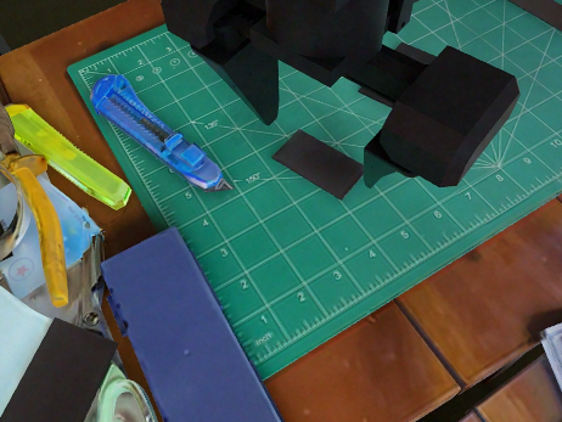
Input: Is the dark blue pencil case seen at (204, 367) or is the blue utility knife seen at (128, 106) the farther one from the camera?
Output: The blue utility knife sits farther back.
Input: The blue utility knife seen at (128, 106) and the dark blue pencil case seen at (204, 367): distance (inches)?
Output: Best guess: 8.3 inches.
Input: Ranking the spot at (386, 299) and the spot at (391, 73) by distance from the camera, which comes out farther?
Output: The spot at (386, 299) is more distant.
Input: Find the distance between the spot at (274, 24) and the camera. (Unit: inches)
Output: Looks like 9.4 inches.
